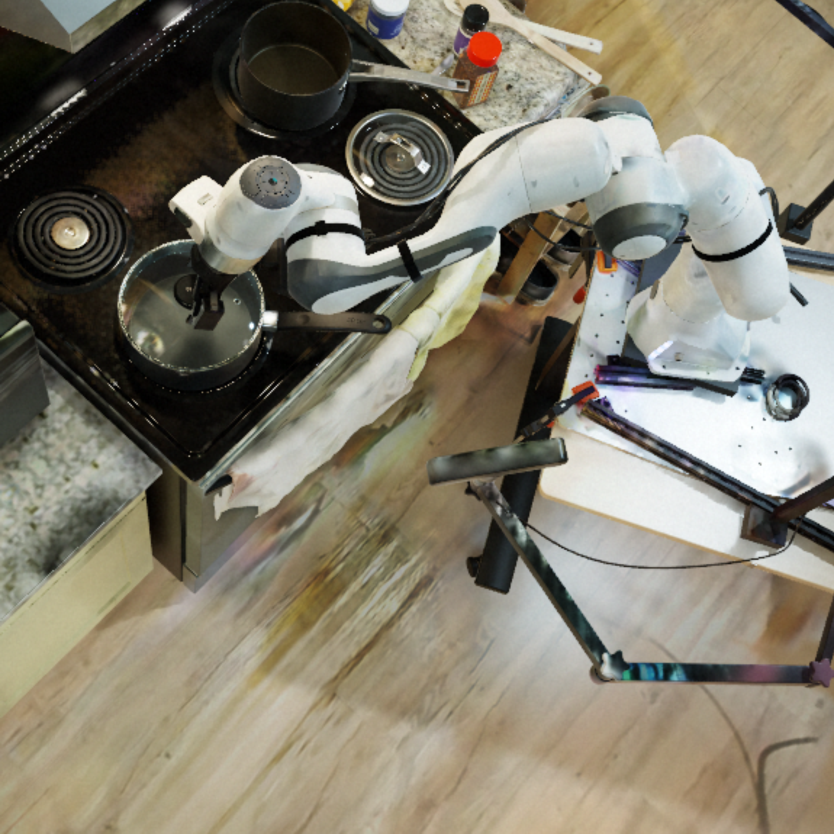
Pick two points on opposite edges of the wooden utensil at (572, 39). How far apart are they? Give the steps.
Actual size ≈ 14.6 cm
Edge pixels: (525, 25), (601, 48)
Size in the image = √((601 − 525)² + (48 − 25)²) = 79 px
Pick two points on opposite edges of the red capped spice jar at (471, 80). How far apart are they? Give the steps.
Actual size ≈ 7.2 cm
Edge pixels: (452, 73), (491, 88)
Size in the image = √((491 − 452)² + (88 − 73)²) = 42 px
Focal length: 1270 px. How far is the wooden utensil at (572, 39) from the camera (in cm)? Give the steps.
Depth = focal length × actual size / size in the image = 1270 × 14.6 / 79 = 234.7 cm
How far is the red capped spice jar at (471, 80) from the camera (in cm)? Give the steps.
Depth = focal length × actual size / size in the image = 1270 × 7.2 / 42 = 217.7 cm
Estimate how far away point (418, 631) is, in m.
2.735
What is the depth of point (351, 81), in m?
2.118
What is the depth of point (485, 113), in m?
2.218
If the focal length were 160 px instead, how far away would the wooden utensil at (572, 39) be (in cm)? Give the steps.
Depth = focal length × actual size / size in the image = 160 × 14.6 / 79 = 29.6 cm
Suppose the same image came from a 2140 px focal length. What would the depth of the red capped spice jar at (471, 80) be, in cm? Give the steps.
Depth = focal length × actual size / size in the image = 2140 × 7.2 / 42 = 366.9 cm
